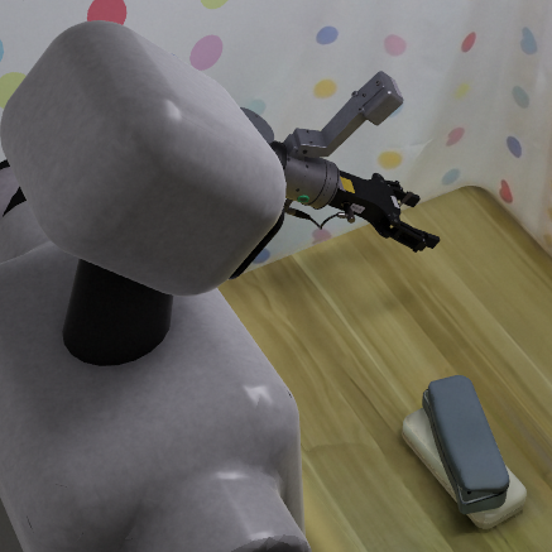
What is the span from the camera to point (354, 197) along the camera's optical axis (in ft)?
4.335

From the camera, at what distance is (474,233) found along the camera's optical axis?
5.311ft

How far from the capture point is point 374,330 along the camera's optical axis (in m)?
1.498

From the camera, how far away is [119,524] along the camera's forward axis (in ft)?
2.364

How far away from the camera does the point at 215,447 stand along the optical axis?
0.736 meters

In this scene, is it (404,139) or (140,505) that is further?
(404,139)

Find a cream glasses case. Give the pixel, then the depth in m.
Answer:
(426, 447), 1.327 m

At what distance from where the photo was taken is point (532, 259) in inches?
62.06

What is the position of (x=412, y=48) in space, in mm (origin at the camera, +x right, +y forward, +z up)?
(170, 1420, 283)

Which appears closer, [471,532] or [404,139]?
[471,532]

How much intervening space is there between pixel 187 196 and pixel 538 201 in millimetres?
976

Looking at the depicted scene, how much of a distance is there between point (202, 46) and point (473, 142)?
1.501 ft

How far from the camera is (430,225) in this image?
1.634 meters

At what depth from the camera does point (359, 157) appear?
1577mm

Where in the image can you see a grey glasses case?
[460, 402]

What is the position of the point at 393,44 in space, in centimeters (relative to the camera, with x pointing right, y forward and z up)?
(14.6, 141.7, 28.7)

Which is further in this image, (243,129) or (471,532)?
(471,532)

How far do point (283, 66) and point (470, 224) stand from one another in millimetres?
386

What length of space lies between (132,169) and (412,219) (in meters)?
1.039
